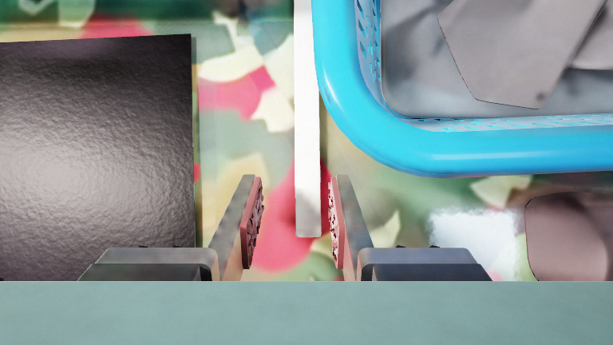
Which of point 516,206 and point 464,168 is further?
point 516,206

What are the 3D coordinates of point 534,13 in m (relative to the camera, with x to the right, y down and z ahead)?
(0.095, -0.066, 0.154)

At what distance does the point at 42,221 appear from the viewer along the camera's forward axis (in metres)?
0.169

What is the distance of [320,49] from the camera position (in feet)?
0.385

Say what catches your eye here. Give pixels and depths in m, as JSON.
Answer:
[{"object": "white strip", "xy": [310, 160], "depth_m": 0.172}]

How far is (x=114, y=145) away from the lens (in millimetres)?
174

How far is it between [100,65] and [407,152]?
0.154 meters

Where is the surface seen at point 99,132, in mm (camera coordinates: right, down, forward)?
(-98, -19, 175)

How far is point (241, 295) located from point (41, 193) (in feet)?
0.501

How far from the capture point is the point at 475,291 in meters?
0.067

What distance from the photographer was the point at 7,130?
0.175 m

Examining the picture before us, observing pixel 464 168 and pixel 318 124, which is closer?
pixel 464 168

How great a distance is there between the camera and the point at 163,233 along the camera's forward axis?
0.552 ft

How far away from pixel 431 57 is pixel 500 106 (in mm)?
37

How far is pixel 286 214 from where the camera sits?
17.4 centimetres

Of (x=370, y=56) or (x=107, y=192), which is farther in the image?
(x=107, y=192)

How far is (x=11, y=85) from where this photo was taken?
7.00 inches

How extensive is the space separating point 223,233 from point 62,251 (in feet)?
0.345
